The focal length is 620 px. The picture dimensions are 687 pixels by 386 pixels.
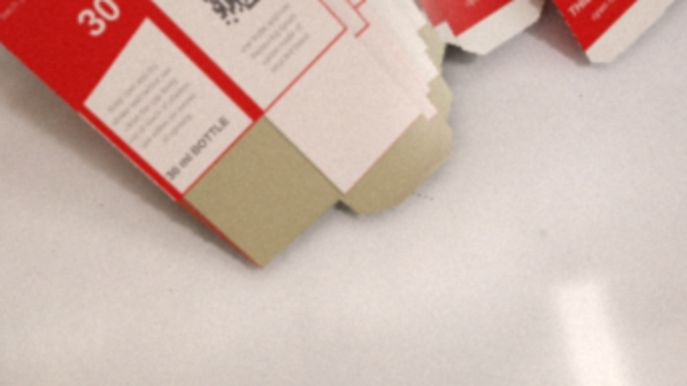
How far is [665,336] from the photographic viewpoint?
0.294 metres

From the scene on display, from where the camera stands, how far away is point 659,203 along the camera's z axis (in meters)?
0.313

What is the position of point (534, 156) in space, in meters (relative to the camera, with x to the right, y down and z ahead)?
(0.097, -0.018, 0.314)

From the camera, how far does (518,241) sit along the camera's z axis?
30.1 centimetres

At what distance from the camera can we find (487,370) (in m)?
0.282

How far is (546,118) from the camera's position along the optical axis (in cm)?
32.0

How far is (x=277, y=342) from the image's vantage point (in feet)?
0.911

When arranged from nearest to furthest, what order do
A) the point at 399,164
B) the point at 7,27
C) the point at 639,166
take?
the point at 7,27, the point at 399,164, the point at 639,166

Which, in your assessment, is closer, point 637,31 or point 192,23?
point 192,23

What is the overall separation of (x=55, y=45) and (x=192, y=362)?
0.145 meters

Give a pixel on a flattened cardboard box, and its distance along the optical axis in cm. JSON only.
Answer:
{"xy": [247, 61], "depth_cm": 27.7}

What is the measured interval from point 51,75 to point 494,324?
0.729 ft

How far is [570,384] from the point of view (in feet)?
0.930

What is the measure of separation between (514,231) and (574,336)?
0.187 ft

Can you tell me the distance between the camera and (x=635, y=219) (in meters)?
0.309

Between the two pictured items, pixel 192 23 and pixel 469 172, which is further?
pixel 469 172

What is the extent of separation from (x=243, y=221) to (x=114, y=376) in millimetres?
87

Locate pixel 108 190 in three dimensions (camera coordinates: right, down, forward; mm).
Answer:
(-109, -1, 290)
